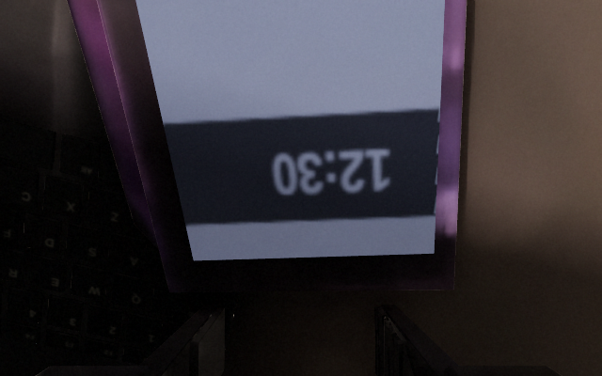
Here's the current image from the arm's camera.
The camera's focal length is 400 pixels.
Query: Given the gripper's current pointing direction, how far ahead of the fingertips is the point at (465, 302)?
1) 7 cm 2) 12 cm 3) 4 cm 4) 2 cm
Result: 4)
Query: Given the gripper's current pointing direction, how far ahead of the fingertips is the point at (12, 344)? I need it in centimeters. Roughly is fine.
Result: 1 cm
Query: Measure how far the point at (465, 302) sits above or below the gripper's centerline in the wrist view. I need it in centimeters. Roughly is fine.
Result: Up 1 cm
Query: Right or left: which way to slide the gripper toward the point at (12, 344)?
1) right 2) left
Result: 2)
Query: Tell me how far the end effector's fingertips are from the point at (477, 325).
1) 38 cm 2) 23 cm 3) 15 cm 4) 9 cm
Result: 4)
